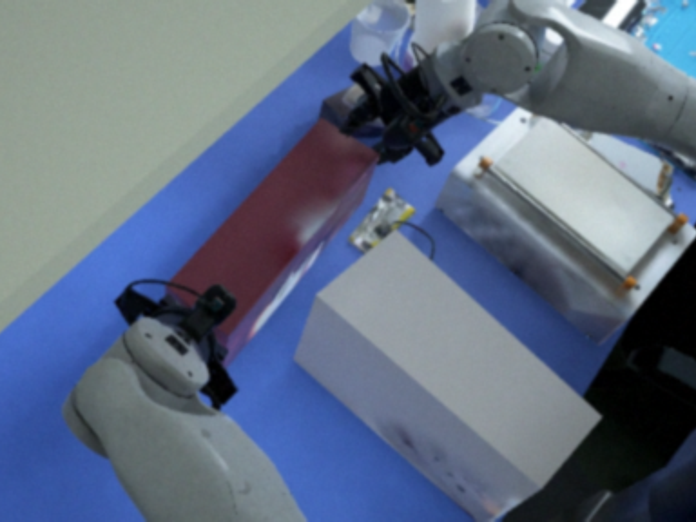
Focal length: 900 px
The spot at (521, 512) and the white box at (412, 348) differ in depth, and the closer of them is the white box at (412, 348).
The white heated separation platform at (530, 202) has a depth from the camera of 1.11 meters.
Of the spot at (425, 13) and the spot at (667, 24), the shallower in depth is the spot at (425, 13).
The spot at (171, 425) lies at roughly 0.65 meters from the camera.
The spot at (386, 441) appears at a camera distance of 1.05 meters.
